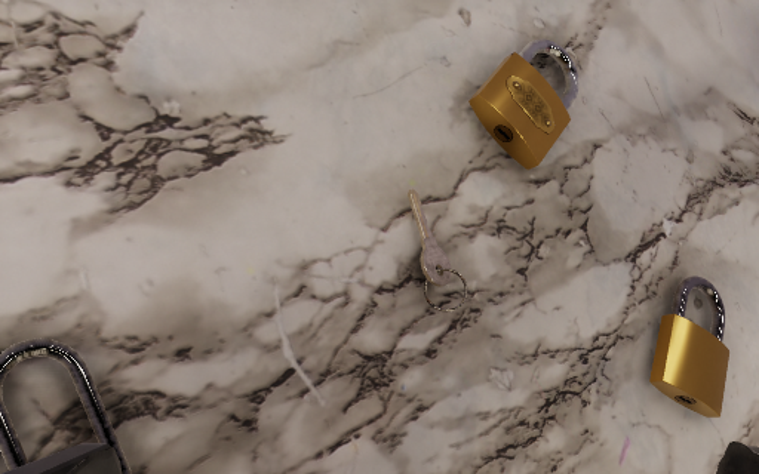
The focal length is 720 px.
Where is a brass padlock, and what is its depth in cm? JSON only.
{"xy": [681, 356], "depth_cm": 30.0}
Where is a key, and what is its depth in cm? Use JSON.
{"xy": [438, 258], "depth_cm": 25.9}
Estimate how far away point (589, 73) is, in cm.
32.8
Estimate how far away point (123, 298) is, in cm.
20.6
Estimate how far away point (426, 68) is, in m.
0.281
